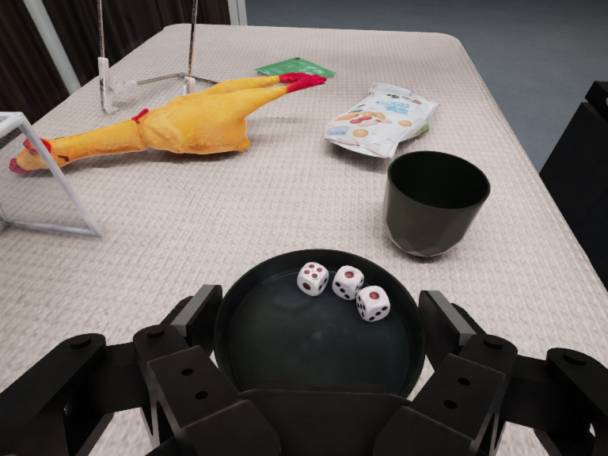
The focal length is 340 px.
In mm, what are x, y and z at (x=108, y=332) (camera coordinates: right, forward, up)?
(-140, 246, -74)

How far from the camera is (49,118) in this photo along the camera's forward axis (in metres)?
0.467

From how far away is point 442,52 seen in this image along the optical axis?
25.15 inches

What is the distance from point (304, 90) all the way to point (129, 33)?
0.685m

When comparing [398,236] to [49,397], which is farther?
[398,236]

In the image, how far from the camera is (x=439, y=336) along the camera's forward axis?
0.386 ft

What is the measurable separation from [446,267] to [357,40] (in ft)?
1.879

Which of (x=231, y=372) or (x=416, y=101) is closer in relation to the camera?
(x=231, y=372)

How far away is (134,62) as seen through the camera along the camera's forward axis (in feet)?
2.001

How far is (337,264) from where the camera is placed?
0.168m

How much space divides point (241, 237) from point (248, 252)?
20 mm

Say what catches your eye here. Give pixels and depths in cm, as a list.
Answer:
- silver wire stand (121,87): 46.2 cm
- black cup (439,206): 31.3 cm
- white die (307,279): 15.2 cm
- orange rubber chicken (218,123): 36.1 cm
- white snack bag (390,113): 39.7 cm

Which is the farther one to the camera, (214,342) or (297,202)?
(297,202)

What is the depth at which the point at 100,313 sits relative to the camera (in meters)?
0.256

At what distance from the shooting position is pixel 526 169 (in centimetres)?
38.1

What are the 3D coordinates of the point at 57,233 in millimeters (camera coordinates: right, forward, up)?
(-226, 315, -5)

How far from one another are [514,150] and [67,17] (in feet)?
3.218

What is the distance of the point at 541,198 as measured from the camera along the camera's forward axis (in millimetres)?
347
